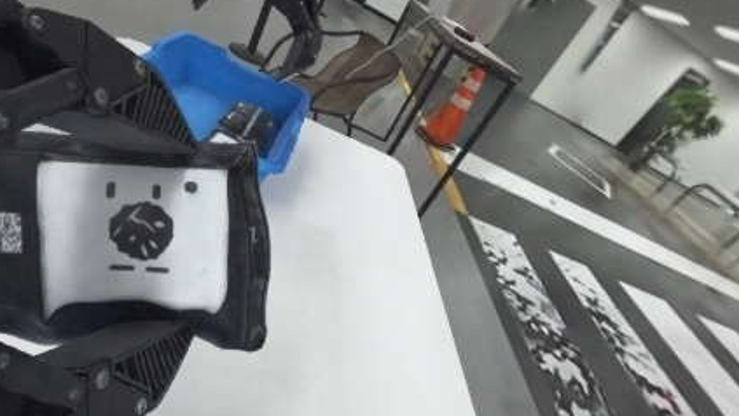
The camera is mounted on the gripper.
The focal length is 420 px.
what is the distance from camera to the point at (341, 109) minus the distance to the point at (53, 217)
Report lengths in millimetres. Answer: 1938 millimeters farther.
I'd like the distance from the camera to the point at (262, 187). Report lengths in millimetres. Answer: It's roughly 597 millimeters from the lens.
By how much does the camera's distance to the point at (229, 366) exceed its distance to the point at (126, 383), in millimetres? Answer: 230 millimeters behind.
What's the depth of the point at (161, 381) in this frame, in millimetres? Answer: 143 millimeters.
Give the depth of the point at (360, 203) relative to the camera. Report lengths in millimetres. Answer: Estimated at 703 millimeters.
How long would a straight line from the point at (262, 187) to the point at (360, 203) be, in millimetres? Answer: approx 175 millimeters
